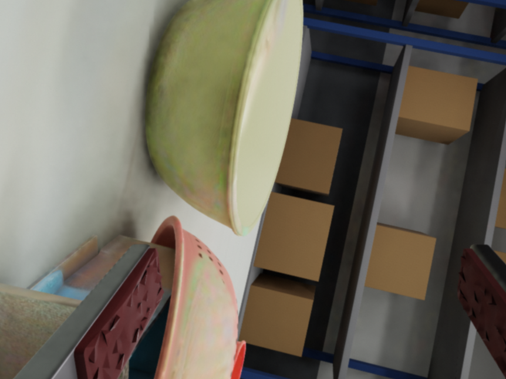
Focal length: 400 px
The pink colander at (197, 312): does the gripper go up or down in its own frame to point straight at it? Move the gripper down.
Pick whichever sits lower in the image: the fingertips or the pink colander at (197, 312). In the image, the pink colander at (197, 312) appears lower than the fingertips.
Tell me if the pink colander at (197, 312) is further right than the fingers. No.
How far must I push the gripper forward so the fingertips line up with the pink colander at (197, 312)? Close to 5.7 inches.
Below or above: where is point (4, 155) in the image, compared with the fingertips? Point (4, 155) appears above the fingertips in the image.
